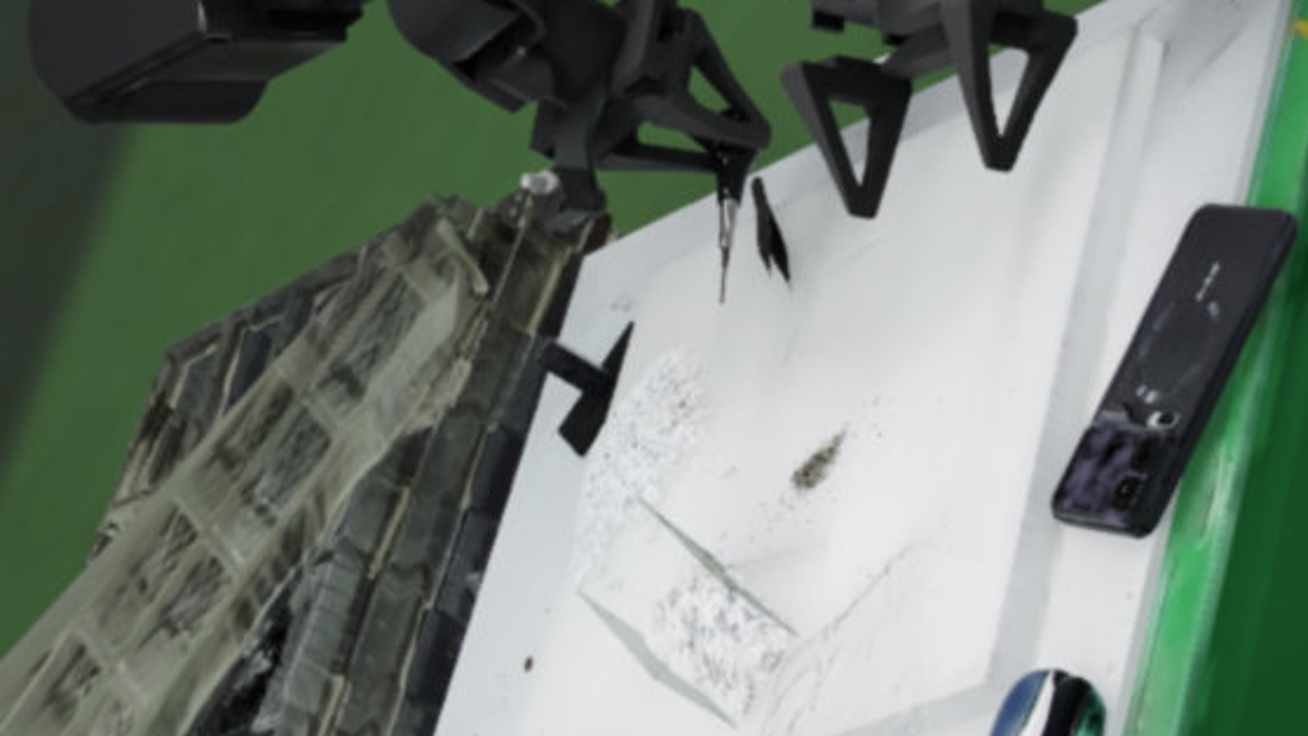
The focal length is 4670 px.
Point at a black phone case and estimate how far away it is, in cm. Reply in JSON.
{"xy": [1215, 298], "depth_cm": 211.3}
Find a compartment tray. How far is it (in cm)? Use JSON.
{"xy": [259, 530], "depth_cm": 260.5}
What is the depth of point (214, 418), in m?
2.859
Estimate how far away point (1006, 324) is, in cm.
222.7
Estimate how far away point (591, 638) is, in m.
2.404
